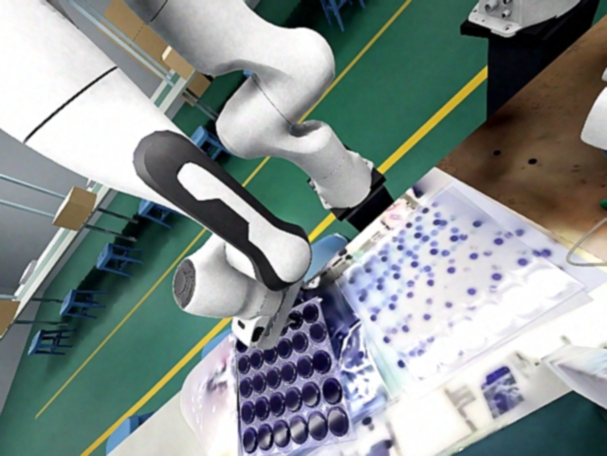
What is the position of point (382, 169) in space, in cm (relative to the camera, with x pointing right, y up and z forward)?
(53.8, 39.6, 156.1)

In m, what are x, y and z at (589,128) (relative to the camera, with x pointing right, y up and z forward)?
(0.331, 0.115, 0.266)

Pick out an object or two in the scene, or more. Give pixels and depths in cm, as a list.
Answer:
- translucent rectangular sheet [434,313]: 45.7 cm
- transparent sheet [504,218]: 45.1 cm
- tray [321,380]: 51.6 cm

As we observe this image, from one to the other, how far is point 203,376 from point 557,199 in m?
0.952

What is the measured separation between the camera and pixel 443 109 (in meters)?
1.459

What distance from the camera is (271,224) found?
0.291 meters

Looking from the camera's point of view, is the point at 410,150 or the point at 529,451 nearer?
the point at 529,451

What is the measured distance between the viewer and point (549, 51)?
56.1 cm

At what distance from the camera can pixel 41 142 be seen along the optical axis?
193 millimetres

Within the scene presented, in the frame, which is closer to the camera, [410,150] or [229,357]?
[229,357]

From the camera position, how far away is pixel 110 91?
0.661 feet

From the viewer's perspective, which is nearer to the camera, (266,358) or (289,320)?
(289,320)

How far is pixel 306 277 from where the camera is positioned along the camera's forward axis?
1063mm

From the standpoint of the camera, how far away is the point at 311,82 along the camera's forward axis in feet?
1.243

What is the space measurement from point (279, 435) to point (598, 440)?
534 mm

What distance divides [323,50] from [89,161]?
0.351 meters

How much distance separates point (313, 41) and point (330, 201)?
0.370m

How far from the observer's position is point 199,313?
0.331m
